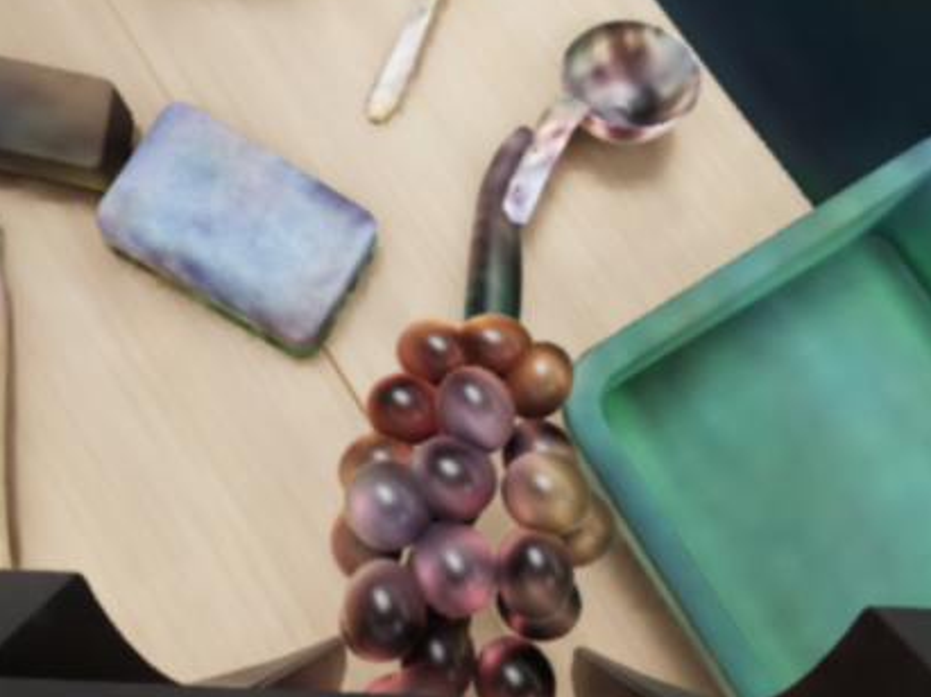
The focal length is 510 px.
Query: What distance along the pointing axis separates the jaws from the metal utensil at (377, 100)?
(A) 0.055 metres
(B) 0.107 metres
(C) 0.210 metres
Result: (C) 0.210 metres
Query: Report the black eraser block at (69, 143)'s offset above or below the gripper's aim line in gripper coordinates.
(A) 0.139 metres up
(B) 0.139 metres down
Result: (A) 0.139 metres up
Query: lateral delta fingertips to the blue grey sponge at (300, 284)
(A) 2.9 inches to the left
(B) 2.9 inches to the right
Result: (A) 2.9 inches to the left
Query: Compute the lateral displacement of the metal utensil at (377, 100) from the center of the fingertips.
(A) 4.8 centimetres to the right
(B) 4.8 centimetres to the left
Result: (B) 4.8 centimetres to the left
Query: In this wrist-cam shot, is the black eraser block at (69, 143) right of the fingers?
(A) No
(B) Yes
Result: (A) No
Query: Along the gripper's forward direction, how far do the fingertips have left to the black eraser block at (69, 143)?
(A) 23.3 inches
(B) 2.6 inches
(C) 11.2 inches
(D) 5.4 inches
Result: (D) 5.4 inches
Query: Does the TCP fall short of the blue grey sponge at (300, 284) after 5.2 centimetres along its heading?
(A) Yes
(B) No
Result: (A) Yes
